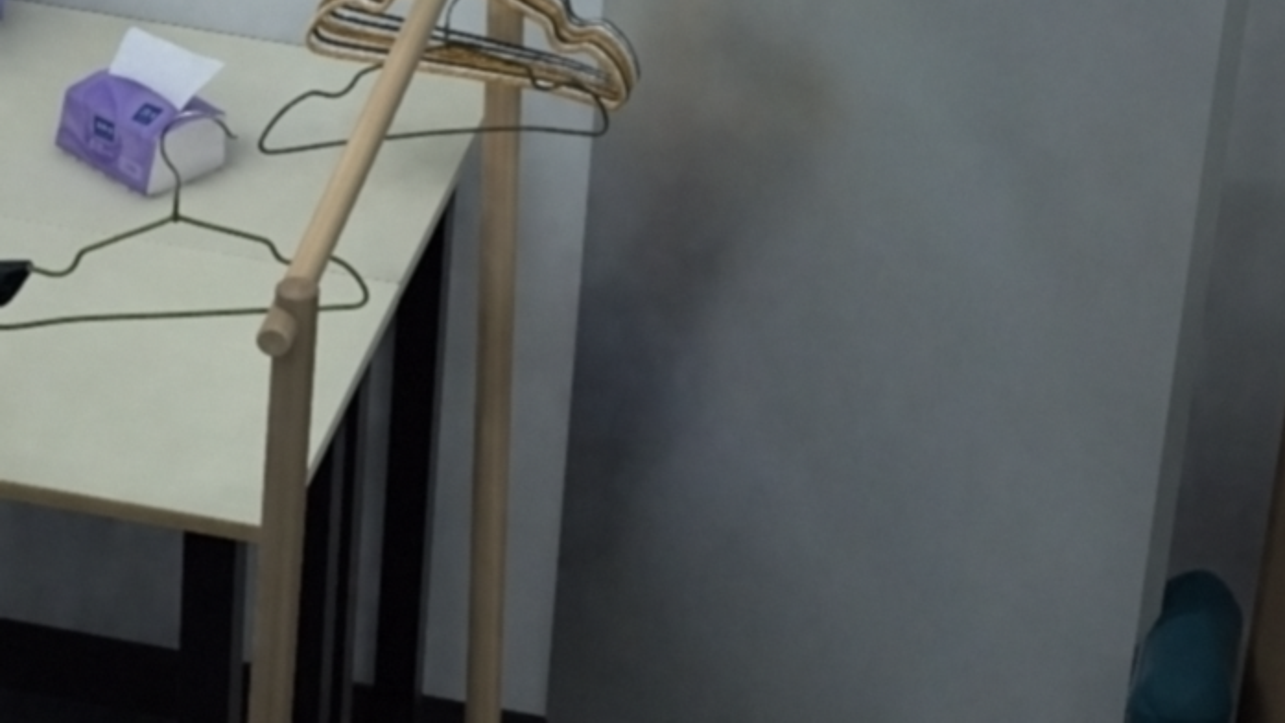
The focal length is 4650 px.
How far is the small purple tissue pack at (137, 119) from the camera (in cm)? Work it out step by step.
Physical span ≈ 12.9 cm
Edge pixels: (107, 173), (179, 46)
Span in pixels = √((179 − 107)² + (173 − 46)²) = 146 px
Depth = focal length × physical span ÷ span in pixels = 4650 × 12.9 ÷ 146 = 410.9 cm
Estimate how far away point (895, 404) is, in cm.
400.9
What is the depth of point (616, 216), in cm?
429.4
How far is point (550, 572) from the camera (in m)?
4.52
